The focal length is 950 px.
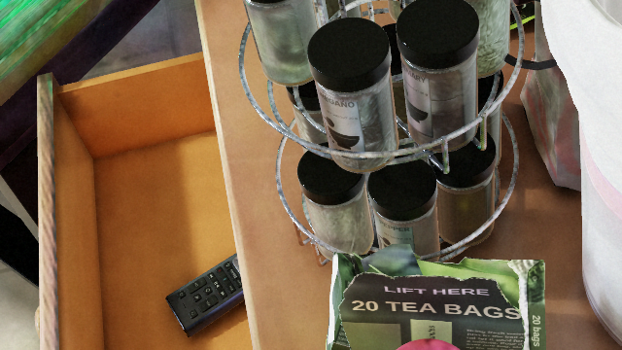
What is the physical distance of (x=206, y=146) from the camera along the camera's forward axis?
3.646ft

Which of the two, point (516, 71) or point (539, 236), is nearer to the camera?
point (516, 71)

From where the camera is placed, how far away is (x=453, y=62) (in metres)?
0.506

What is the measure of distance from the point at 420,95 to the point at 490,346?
149mm

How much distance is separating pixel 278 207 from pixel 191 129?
1.304 ft

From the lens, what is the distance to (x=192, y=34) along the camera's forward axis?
2.143m

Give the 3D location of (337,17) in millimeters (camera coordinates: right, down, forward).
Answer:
(17, -102, 609)

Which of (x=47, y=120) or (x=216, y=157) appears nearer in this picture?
(x=47, y=120)

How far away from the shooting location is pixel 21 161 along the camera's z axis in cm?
111.9

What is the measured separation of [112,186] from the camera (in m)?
1.097

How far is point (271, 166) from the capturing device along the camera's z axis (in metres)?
0.768

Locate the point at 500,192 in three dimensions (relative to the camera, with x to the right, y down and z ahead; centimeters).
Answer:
(14.4, 1.4, 72.2)

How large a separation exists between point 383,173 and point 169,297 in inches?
16.54

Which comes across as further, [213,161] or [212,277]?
[213,161]

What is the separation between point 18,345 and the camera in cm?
173.6

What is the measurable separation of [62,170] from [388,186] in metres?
0.480

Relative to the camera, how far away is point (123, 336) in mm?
979
